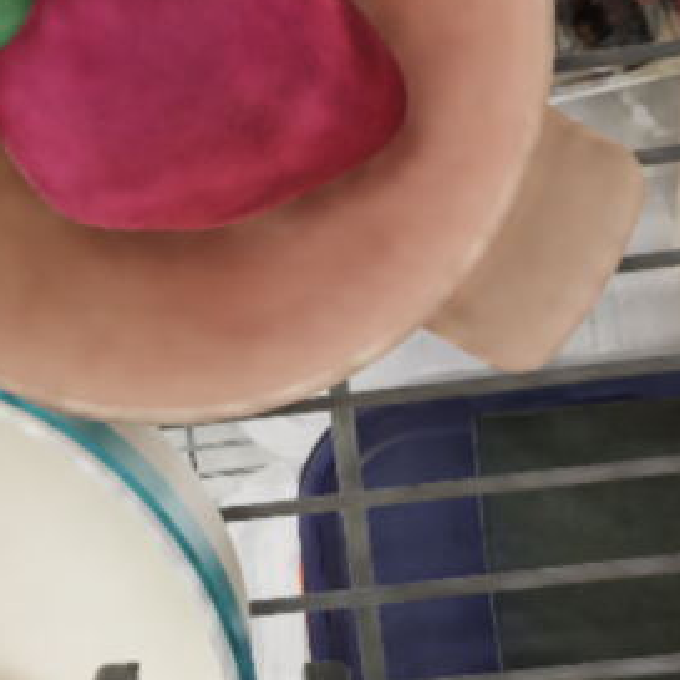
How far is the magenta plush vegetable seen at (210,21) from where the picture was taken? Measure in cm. ~18.1 centimeters
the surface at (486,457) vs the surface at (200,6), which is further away the surface at (486,457)
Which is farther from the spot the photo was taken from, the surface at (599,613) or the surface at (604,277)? the surface at (599,613)
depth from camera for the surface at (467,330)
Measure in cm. ~18.9 centimeters
